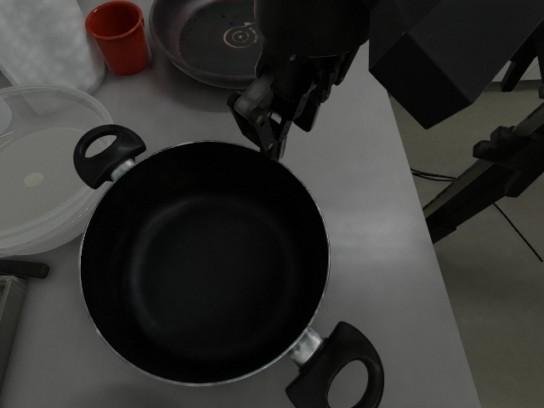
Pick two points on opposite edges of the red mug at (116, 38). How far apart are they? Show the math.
Real size ~ 7.8 cm
Edge pixels: (97, 43), (145, 33)
Size in the image = sqrt((145 - 97)**2 + (43 - 33)**2) = 49 px
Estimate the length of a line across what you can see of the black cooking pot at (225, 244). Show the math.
Real size ~ 25.3 cm
Edge pixels: (211, 385), (247, 146)
Size in the image = sqrt((247 - 211)**2 + (385 - 146)**2) = 242 px
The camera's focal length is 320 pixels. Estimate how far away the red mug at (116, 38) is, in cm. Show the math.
Distance from the camera = focal length * real size / size in the image = 320 * 7.8 / 49 = 50.9 cm
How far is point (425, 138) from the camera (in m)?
1.552
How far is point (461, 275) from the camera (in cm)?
127.1
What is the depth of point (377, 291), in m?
0.388
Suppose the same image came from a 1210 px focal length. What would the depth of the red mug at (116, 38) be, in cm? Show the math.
Distance from the camera = focal length * real size / size in the image = 1210 * 7.8 / 49 = 192.6 cm
